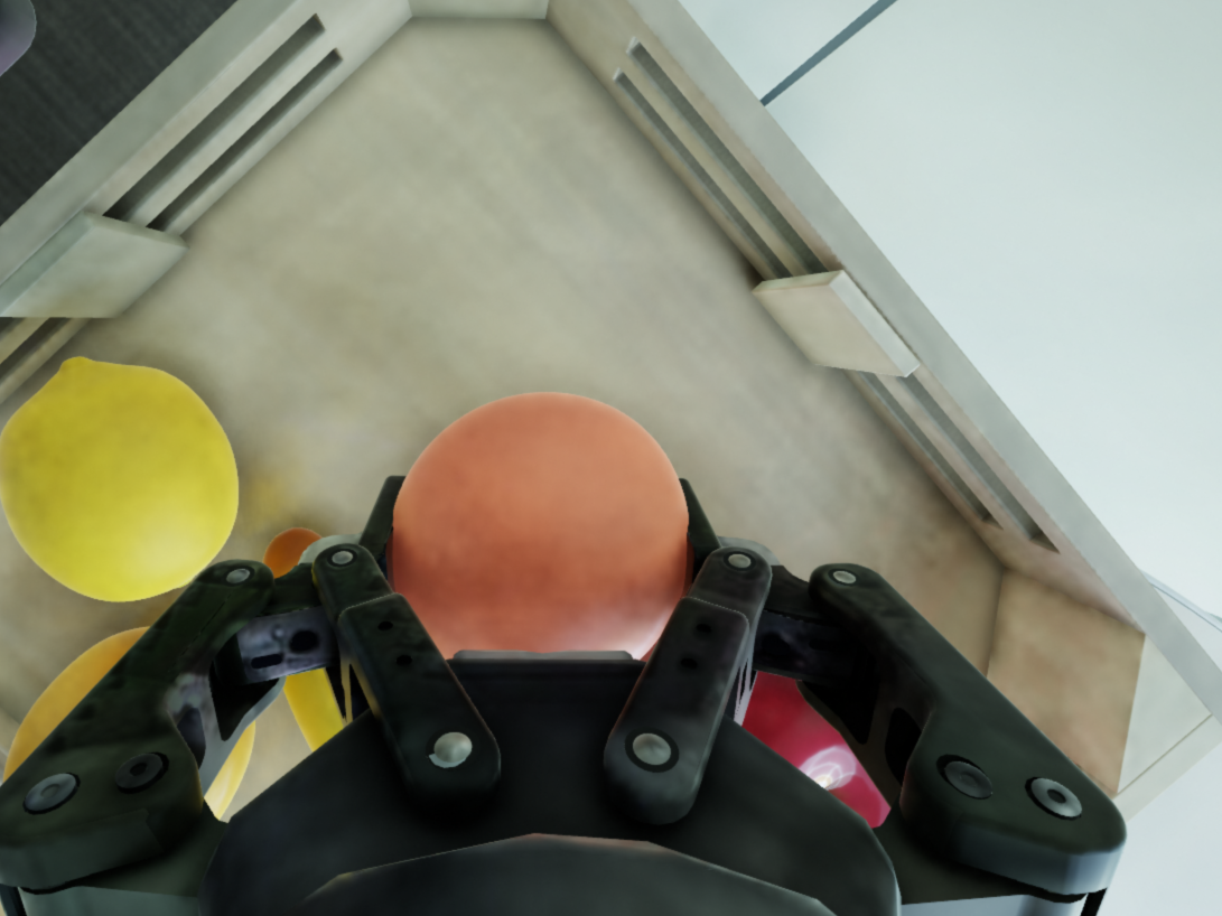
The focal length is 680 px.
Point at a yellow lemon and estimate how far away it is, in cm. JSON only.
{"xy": [111, 501], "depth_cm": 15.5}
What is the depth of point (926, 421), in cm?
19.0
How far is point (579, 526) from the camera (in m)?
0.133
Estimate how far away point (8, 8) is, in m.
0.244
